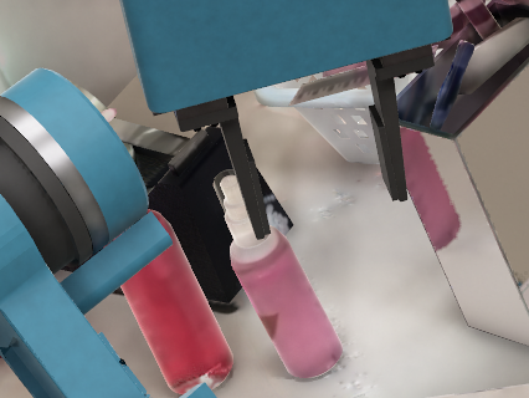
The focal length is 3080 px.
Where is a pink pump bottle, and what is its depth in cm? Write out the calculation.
Position in the image: (303, 353)
Edges: (259, 317), (313, 288)
Apparent span = √((313 - 259)² + (317 - 288)²) = 61 px
Real span ≈ 3.3 cm
Distance from the camera = focal length × real span / apparent span = 3080 × 3.3 / 61 = 166.6 cm
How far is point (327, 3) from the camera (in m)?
1.364
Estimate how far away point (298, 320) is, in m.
1.647
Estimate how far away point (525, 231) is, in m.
1.591
